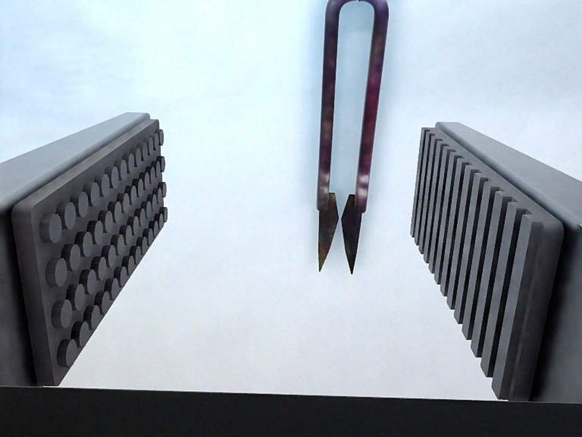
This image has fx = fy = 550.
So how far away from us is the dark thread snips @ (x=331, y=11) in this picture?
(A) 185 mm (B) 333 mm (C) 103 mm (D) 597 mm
A
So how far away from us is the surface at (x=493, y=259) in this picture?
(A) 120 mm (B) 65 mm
B
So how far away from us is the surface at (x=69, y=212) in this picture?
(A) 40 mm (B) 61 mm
B
